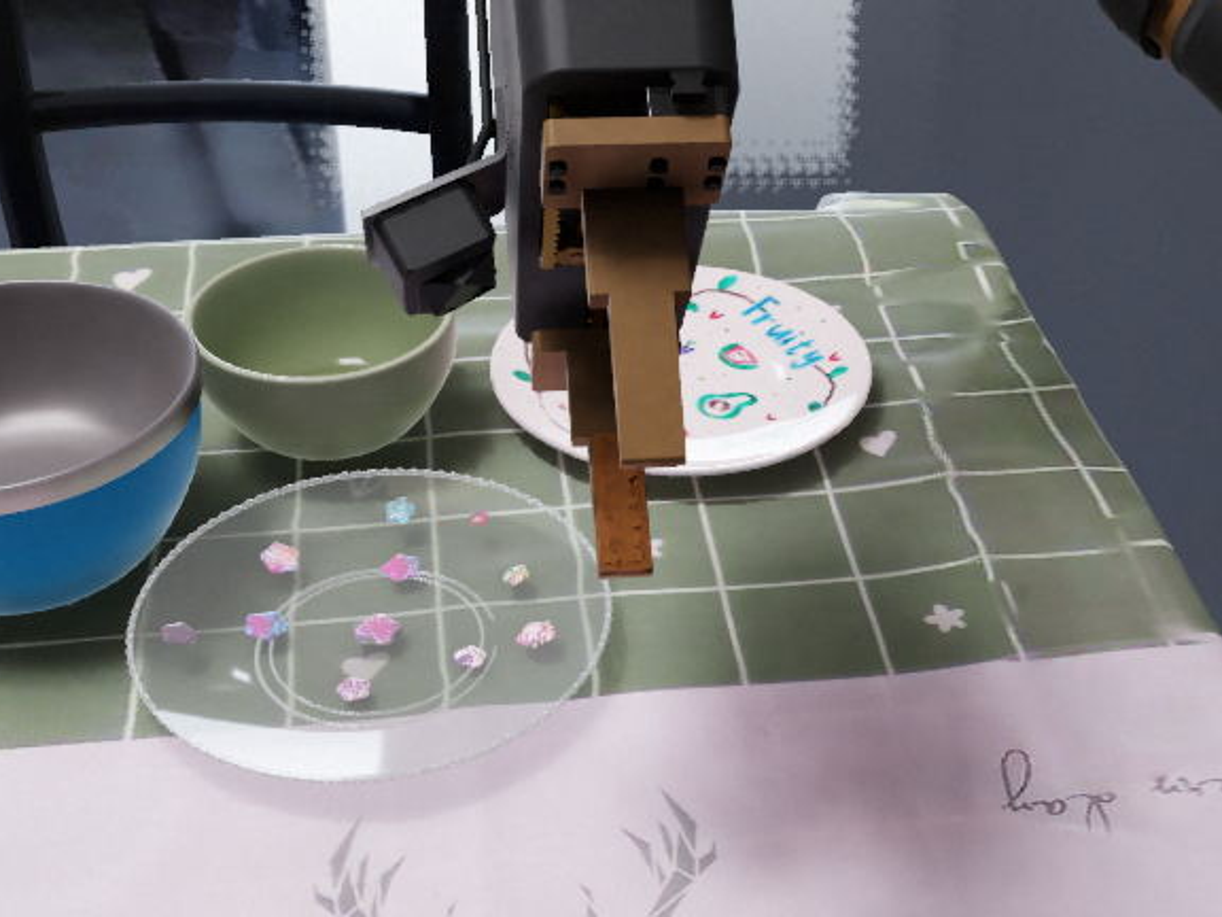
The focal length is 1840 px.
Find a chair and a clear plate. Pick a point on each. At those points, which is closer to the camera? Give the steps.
Chair: at (325, 102), depth ≈ 126.3 cm
Clear plate: at (419, 584), depth ≈ 59.3 cm
Depths: 59.3 < 126.3
Answer: clear plate
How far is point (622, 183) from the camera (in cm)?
38.2
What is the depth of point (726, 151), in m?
0.374
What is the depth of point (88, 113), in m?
1.251
